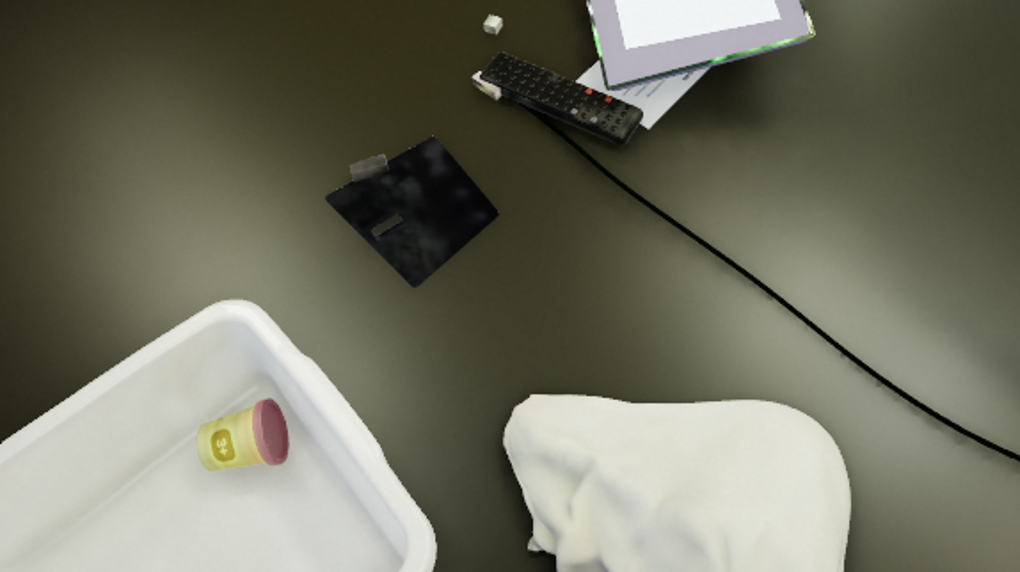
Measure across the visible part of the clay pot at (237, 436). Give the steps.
True span ~ 4.6 cm
Edge pixels: (197, 446), (253, 435)
Span in the image = sqrt((253 - 197)**2 + (446 - 435)**2) = 57 px
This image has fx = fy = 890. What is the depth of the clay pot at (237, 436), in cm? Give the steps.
Depth = focal length * true span / span in the image = 890 * 4.6 / 57 = 71.8 cm
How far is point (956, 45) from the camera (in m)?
0.912
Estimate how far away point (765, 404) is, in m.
0.721
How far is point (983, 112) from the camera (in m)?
0.867
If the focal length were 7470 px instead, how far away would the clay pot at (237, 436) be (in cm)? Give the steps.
Depth = focal length * true span / span in the image = 7470 * 4.6 / 57 = 602.8 cm
